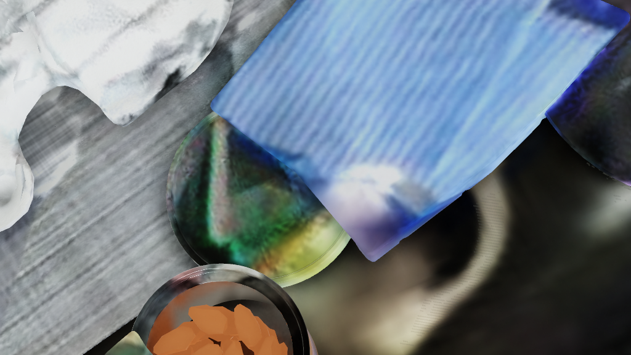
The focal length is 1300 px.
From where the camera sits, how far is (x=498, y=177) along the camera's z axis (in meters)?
0.676

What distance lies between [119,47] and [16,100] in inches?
2.39

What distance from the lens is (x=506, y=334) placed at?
0.652 m

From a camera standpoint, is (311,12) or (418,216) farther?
(311,12)

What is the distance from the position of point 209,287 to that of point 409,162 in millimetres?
120

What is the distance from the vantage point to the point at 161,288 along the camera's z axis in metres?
0.608

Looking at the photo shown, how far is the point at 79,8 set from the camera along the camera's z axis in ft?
2.230

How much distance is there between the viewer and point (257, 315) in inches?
26.21

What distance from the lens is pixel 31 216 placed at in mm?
695

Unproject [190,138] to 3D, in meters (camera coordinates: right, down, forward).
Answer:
(-0.066, -0.020, 0.685)

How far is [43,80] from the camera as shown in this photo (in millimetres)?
692

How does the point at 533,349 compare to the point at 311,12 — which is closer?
the point at 533,349

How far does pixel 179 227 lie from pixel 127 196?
0.039 metres

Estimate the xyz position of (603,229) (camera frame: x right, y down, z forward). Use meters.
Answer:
(0.147, 0.027, 0.662)

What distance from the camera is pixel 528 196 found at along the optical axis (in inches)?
26.43

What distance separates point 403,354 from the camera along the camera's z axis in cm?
65.5

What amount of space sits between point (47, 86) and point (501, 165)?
24.6cm

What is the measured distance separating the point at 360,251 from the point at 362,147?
0.054m

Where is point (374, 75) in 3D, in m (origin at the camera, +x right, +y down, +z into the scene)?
(0.031, -0.053, 0.677)

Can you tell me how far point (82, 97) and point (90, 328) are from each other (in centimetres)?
12.9
